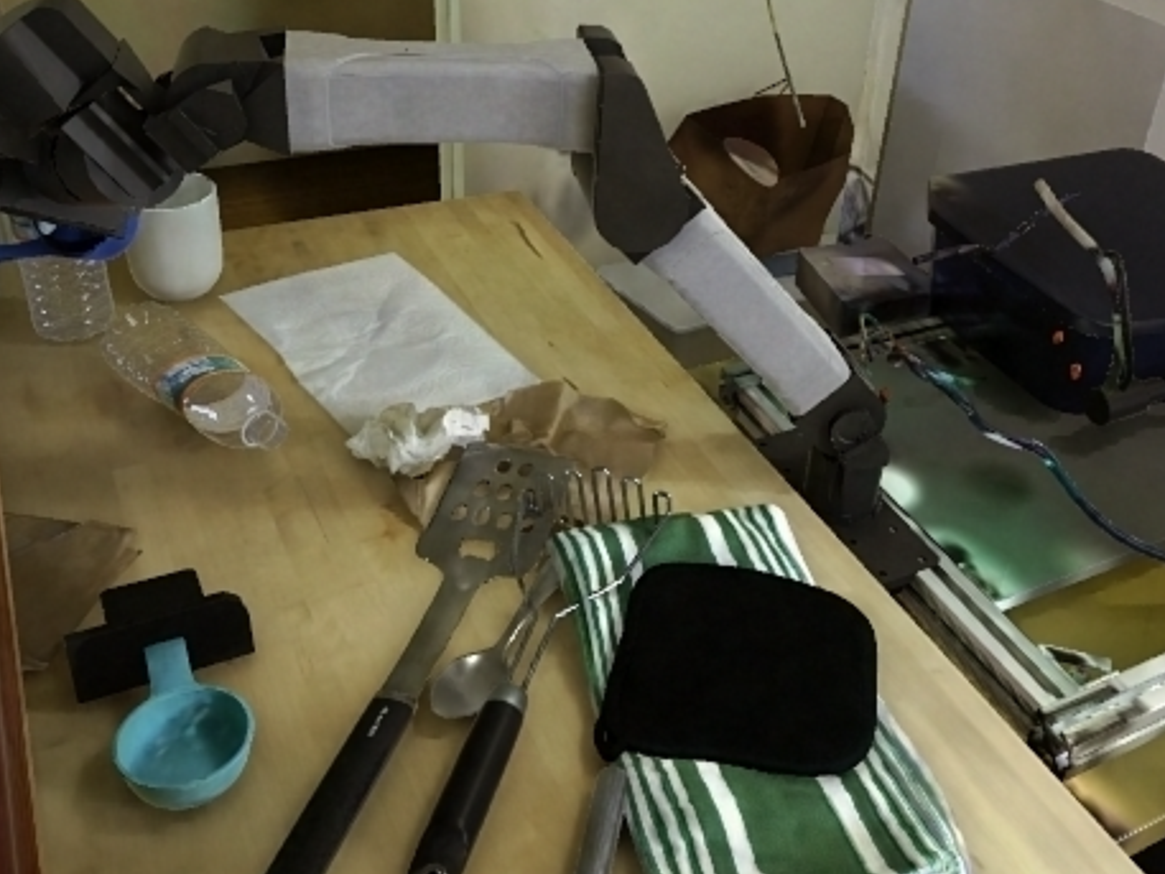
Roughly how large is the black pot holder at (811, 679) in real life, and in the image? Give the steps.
Actual span: about 16.6 cm
Opposite edges: (614, 658), (876, 679)
Span in the image = sqrt((876 - 614)^2 + (679 - 658)^2) = 263 px
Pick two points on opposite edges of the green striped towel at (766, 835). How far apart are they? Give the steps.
Actual span: about 17.9 cm
Opposite edges: (640, 863), (948, 797)
Span in the image = sqrt((948 - 640)^2 + (863 - 797)^2) = 315 px
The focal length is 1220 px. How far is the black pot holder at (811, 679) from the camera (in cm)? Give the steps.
Distance from the camera = focal length * actual span / span in the image = 1220 * 16.6 / 263 = 77.0 cm
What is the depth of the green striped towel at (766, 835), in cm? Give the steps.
Distance from the camera = focal length * actual span / span in the image = 1220 * 17.9 / 315 = 69.3 cm
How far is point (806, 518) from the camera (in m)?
0.934
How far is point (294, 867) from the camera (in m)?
0.615
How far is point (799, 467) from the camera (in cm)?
105.4
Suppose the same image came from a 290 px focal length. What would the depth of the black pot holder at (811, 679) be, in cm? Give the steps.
Distance from the camera = focal length * actual span / span in the image = 290 * 16.6 / 263 = 18.3 cm
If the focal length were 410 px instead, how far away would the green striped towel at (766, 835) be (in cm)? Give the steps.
Distance from the camera = focal length * actual span / span in the image = 410 * 17.9 / 315 = 23.3 cm
